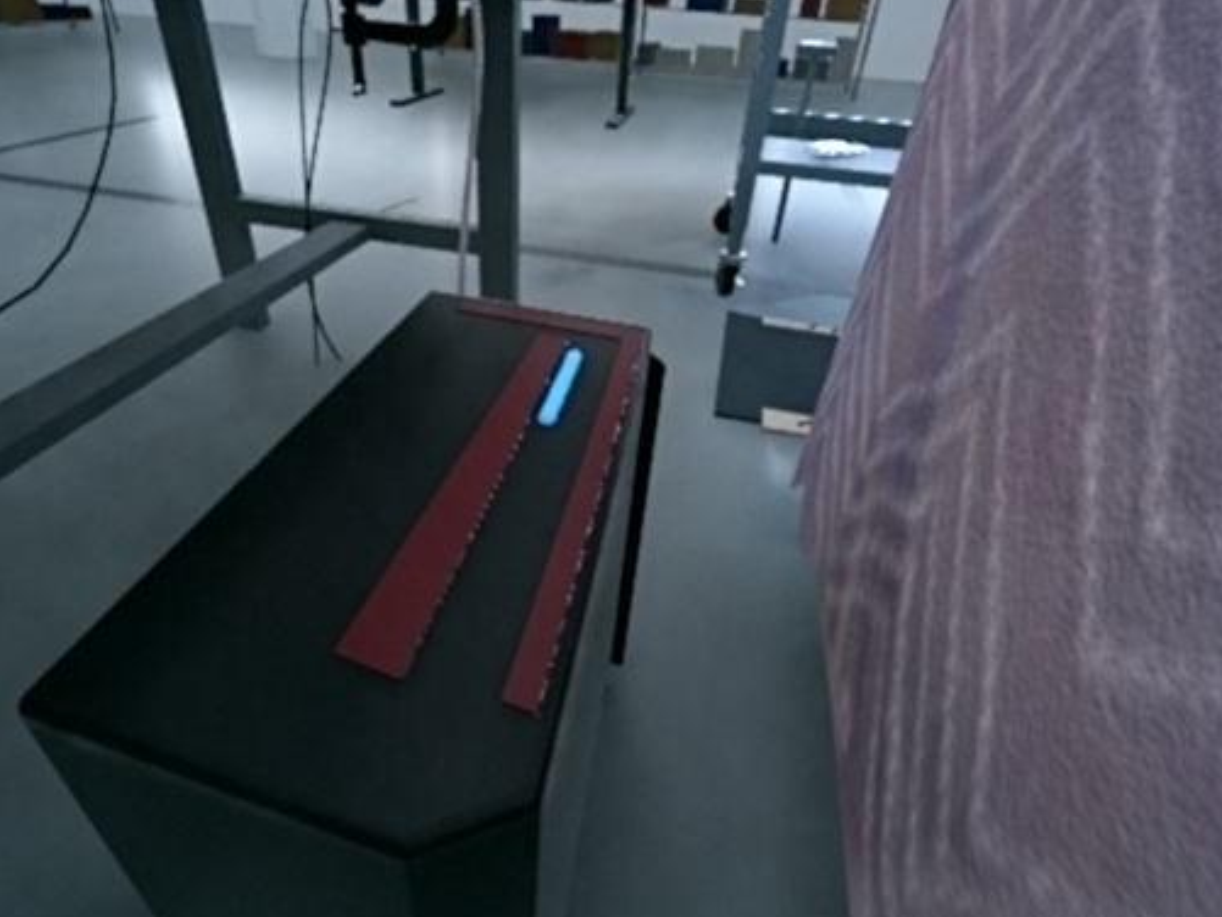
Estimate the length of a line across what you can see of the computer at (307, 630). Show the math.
Actual size ≈ 27.2 cm
Endpoints: (119, 599), (606, 680)
Size in the image = √((606 − 119)² + (680 − 599)²) = 494 px
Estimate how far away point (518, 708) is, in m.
0.255
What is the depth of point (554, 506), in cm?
35.5
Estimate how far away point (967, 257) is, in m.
0.442
